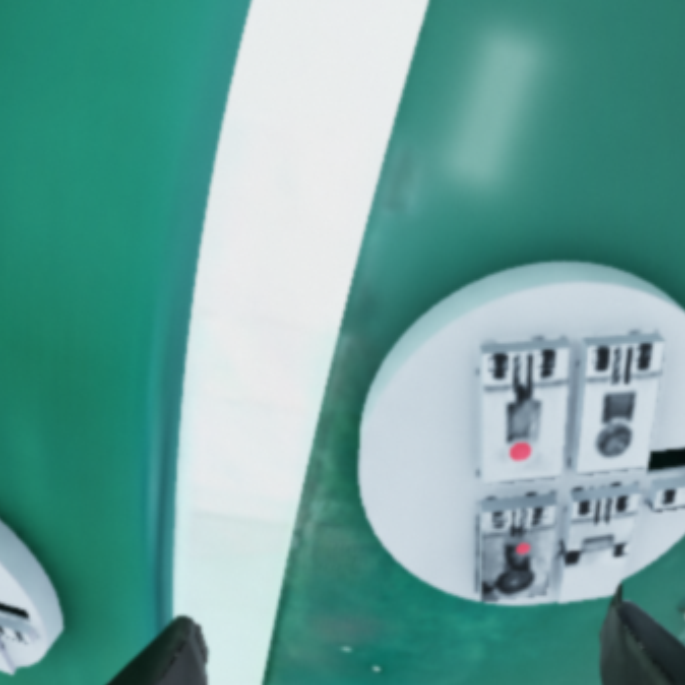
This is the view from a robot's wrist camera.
**Question:** Distance, please: fingertips to the white round disc at 458,452. [mm]
**Answer:** 56

**Question:** The distance from the gripper fingertips to point 41,647 is what? [mm]
**Answer:** 193

**Question:** Straight-line distance, gripper fingertips to point 588,354? [mm]
**Answer:** 72

